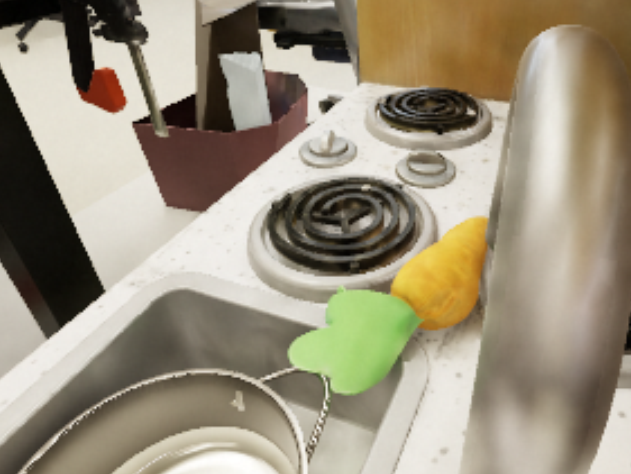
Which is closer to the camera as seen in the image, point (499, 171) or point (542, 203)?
point (542, 203)

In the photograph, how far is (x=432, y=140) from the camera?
1.401 feet

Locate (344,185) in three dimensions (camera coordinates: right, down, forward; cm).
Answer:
(3.0, -4.5, 37.5)

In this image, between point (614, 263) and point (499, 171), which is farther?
point (499, 171)

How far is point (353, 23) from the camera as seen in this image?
1100 millimetres

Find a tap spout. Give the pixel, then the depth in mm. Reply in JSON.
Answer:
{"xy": [513, 448], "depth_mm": 62}

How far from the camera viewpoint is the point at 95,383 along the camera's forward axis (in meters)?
0.297

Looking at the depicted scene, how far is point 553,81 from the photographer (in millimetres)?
63

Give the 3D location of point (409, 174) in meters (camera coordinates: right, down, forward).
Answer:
(0.086, -0.058, 0.395)

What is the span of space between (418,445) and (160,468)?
158 mm

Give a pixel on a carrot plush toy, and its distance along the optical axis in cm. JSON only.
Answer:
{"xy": [434, 288], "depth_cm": 24.9}

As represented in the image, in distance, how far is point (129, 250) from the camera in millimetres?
1324

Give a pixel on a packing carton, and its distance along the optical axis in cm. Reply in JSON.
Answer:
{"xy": [230, 30], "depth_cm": 109.3}

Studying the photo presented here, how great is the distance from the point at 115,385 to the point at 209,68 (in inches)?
37.51

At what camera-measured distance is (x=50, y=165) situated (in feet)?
5.684

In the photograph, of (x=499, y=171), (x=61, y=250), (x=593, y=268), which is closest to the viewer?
(x=593, y=268)

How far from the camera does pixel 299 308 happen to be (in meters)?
0.298

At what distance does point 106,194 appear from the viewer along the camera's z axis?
155.1cm

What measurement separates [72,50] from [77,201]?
96.9 centimetres

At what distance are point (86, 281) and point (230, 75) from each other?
573 mm
